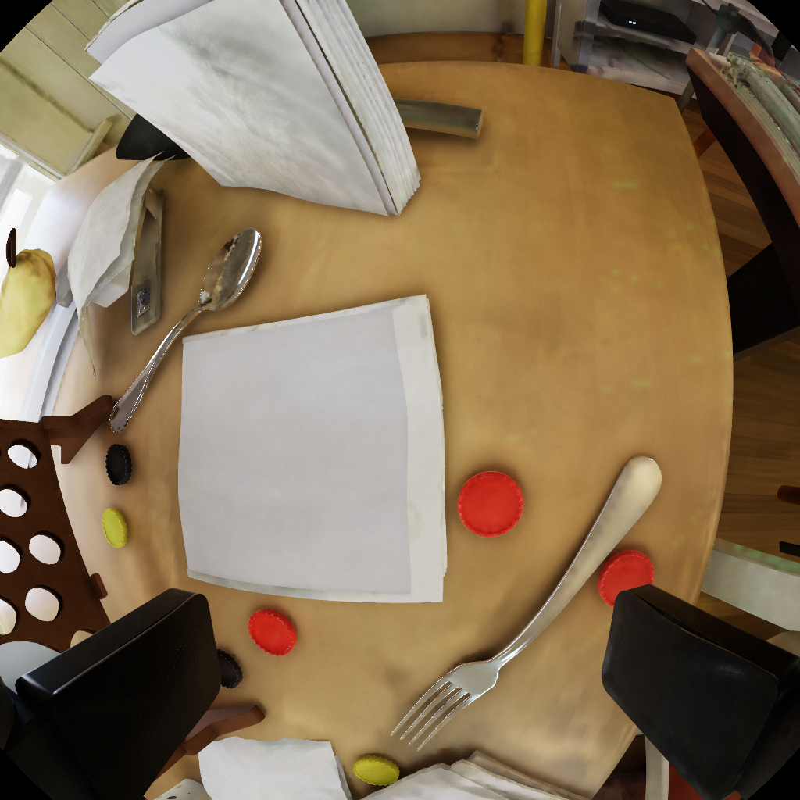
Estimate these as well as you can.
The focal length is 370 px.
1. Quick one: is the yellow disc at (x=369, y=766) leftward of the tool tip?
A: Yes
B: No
A
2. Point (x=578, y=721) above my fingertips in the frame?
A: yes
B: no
B
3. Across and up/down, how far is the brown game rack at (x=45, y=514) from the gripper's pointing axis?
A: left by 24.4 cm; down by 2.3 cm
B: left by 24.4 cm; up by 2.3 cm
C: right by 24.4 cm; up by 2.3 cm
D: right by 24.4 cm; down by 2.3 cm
A
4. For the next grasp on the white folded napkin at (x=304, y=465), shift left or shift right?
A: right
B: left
B
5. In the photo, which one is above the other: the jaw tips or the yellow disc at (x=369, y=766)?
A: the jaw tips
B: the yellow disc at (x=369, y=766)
A
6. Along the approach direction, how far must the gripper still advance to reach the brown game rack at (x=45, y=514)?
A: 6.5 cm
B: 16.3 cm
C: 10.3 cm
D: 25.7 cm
C
